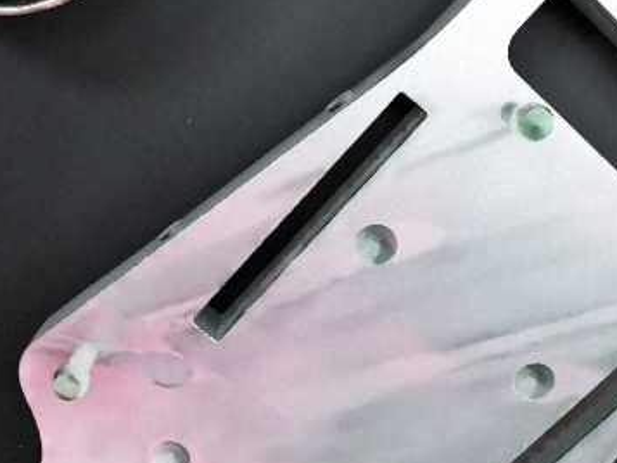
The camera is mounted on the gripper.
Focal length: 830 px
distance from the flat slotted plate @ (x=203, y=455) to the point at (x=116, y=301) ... 2.4 inches.
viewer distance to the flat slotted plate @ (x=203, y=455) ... 10.7 inches.
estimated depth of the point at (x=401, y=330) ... 10.4 inches.
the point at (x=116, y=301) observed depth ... 10.1 inches.
